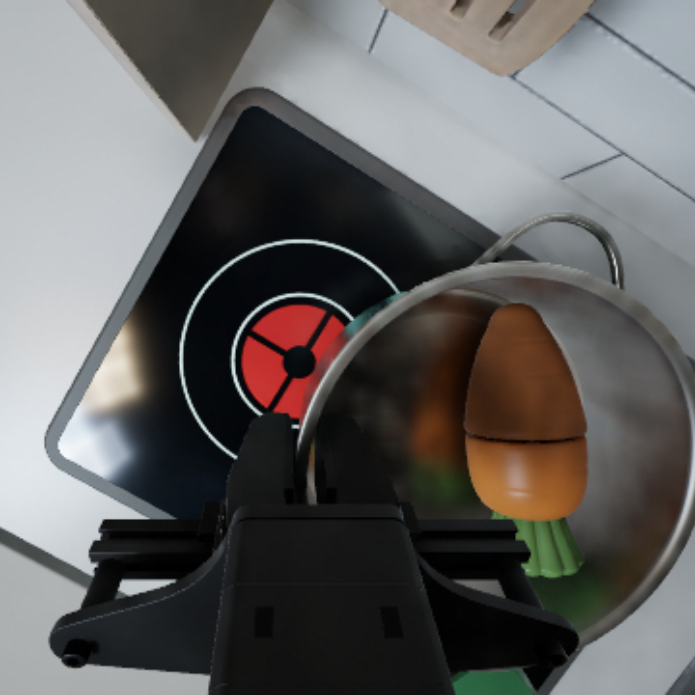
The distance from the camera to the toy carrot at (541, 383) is 14.3 cm.
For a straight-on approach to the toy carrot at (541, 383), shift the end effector 7.5 cm to the right and 1.8 cm up.
